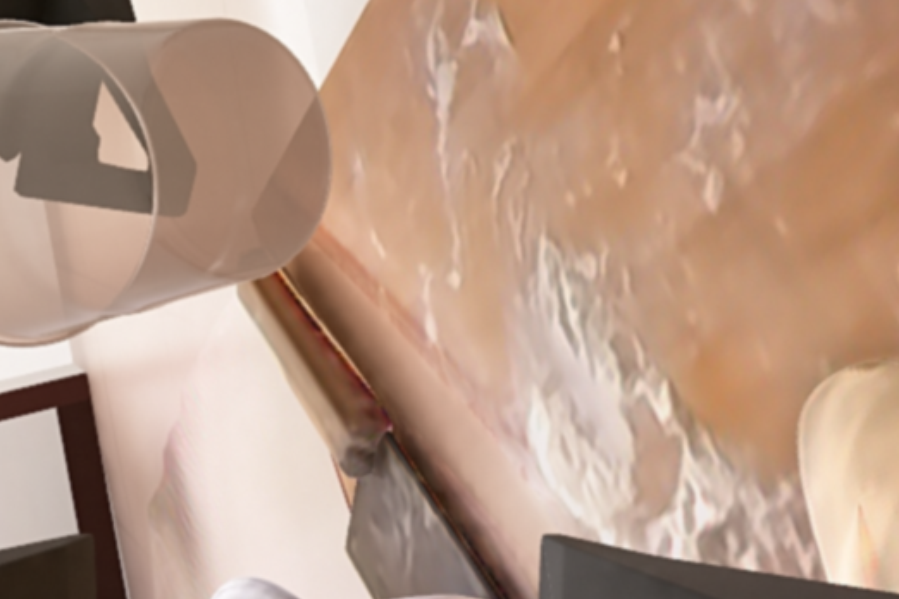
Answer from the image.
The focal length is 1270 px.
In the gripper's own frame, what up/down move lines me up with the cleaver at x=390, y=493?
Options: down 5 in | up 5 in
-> down 5 in
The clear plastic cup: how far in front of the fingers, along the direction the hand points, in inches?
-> 3 in
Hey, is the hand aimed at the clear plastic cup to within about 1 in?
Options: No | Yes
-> No
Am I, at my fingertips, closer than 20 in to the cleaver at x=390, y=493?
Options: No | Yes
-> Yes
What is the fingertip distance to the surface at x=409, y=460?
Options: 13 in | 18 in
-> 13 in
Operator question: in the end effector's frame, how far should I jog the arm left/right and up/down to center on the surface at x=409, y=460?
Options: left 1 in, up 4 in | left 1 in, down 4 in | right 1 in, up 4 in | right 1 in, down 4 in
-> right 1 in, down 4 in
